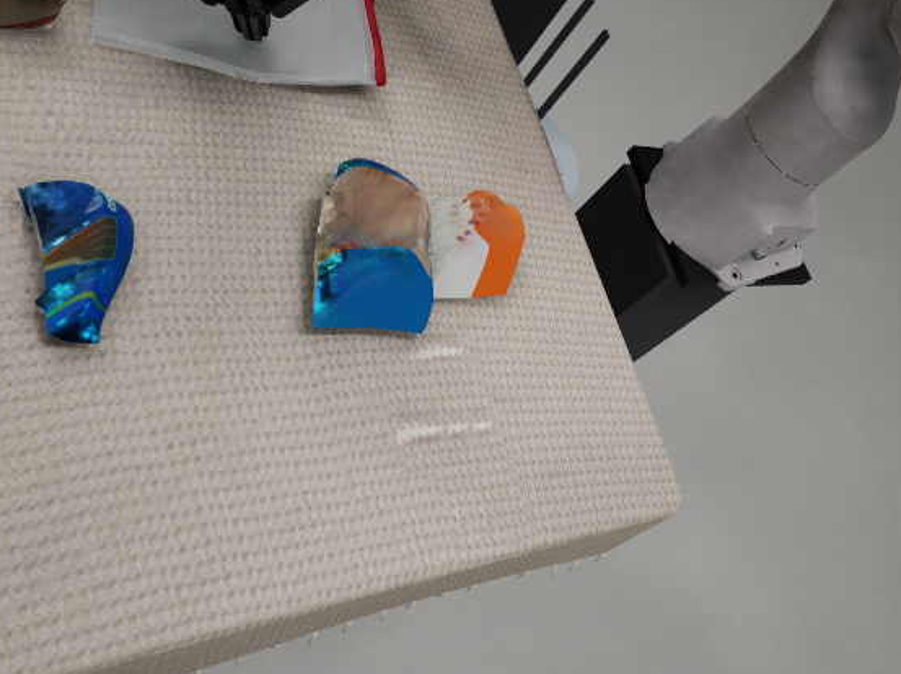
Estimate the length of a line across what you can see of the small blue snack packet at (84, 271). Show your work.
Real span: about 11.3 cm
Endpoints: (72, 181), (95, 343)
Apparent span = sqrt((95 - 72)^2 + (343 - 181)^2) = 164 px
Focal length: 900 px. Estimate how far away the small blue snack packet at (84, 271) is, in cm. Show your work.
Distance from the camera = focal length * real span / apparent span = 900 * 11.3 / 164 = 62.0 cm
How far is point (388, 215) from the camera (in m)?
0.704
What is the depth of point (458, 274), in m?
0.753
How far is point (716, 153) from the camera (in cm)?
89.0
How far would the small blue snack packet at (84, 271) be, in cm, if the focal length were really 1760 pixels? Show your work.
Distance from the camera = focal length * real span / apparent span = 1760 * 11.3 / 164 = 121.3 cm
